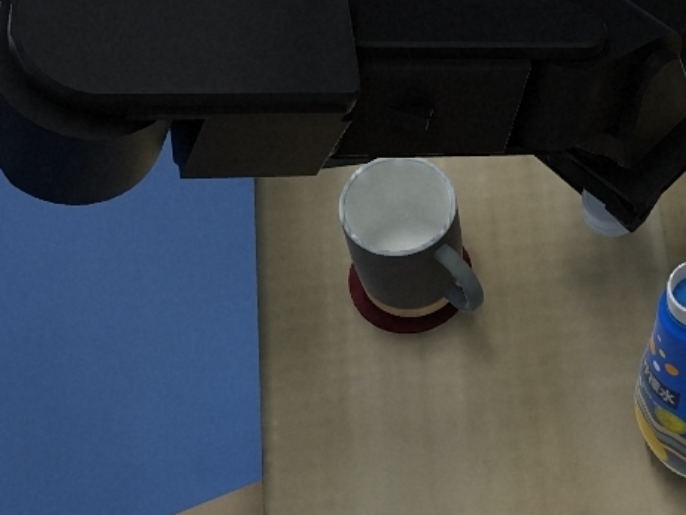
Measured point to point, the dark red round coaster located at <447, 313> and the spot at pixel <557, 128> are 0.29 metres apart.
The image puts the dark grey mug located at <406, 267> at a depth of 1.02 metres.
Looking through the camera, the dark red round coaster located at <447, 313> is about 1.10 metres away.
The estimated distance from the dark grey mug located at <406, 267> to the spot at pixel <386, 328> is 0.09 metres.
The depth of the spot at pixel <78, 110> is 0.71 metres.
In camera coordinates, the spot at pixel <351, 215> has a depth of 1.06 metres.
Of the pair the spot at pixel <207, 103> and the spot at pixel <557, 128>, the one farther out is the spot at pixel <557, 128>.
